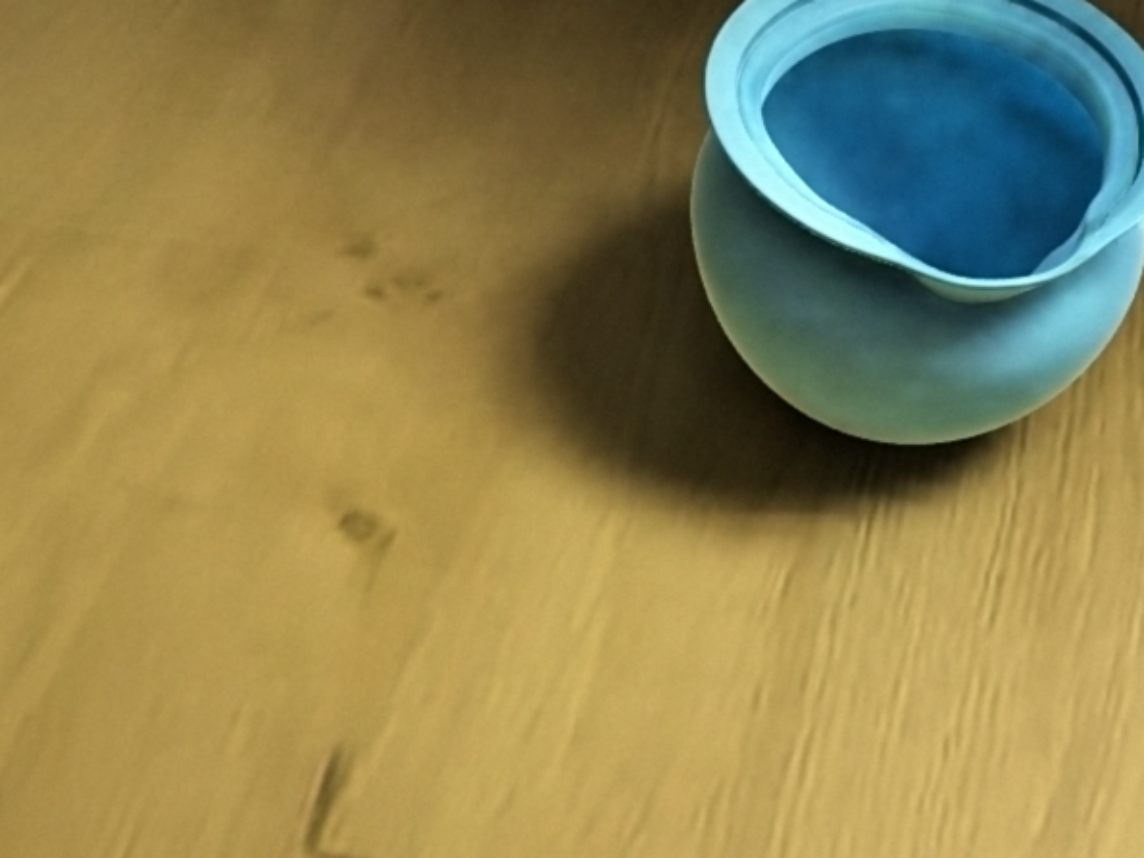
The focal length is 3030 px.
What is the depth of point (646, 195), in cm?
71.6
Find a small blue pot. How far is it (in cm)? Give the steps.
Location: (920, 170)
Edge pixels: (709, 130), (1141, 267)
Size in the image = √((1141 - 709)² + (267 - 130)²) = 453 px
Actual size ≈ 9.8 cm
Distance = focal length × actual size / size in the image = 3030 × 9.8 / 453 = 65.5 cm
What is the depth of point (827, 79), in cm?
69.3
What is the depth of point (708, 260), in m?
0.644
